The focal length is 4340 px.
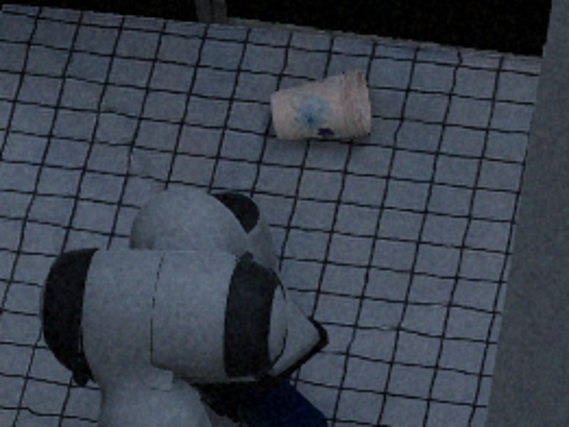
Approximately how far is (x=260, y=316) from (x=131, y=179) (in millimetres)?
933

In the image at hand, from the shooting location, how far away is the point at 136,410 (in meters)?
3.795

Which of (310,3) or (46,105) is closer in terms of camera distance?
(46,105)

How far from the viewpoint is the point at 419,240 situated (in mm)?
4620

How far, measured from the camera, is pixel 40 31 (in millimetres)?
4809

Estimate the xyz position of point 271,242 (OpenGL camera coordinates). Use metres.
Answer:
(-0.013, -0.029, -4.245)

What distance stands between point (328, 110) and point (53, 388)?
1.386 ft

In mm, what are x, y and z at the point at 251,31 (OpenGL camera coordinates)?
(-36, 201, -4785)

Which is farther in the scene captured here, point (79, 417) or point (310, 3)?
point (310, 3)

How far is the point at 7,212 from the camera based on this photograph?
4.684m

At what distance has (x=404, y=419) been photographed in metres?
4.508

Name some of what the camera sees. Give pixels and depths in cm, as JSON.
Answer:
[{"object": "white paper cups", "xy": [288, 118], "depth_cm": 466.2}, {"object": "paper cup", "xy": [362, 105], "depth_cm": 470.8}]

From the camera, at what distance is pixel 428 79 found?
4.727 m

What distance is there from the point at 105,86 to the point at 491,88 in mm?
424

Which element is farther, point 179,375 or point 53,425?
point 53,425

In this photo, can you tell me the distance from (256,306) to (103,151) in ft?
3.160

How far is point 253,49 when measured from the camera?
4772 millimetres

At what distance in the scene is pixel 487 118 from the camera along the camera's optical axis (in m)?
4.694
